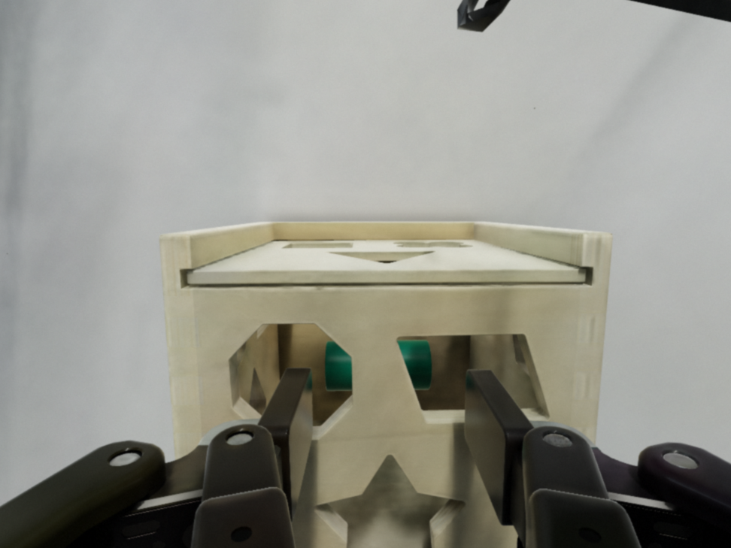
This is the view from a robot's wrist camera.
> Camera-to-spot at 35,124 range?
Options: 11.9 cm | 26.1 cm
26.1 cm
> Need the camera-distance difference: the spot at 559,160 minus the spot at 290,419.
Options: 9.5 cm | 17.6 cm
17.6 cm
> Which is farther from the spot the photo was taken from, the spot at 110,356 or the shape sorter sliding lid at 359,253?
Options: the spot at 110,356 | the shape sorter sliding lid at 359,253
the spot at 110,356
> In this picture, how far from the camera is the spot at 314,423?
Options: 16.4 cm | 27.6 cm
27.6 cm
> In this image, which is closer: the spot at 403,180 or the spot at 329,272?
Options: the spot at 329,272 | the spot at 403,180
the spot at 329,272
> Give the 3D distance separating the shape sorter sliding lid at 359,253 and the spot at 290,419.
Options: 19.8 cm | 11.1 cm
11.1 cm
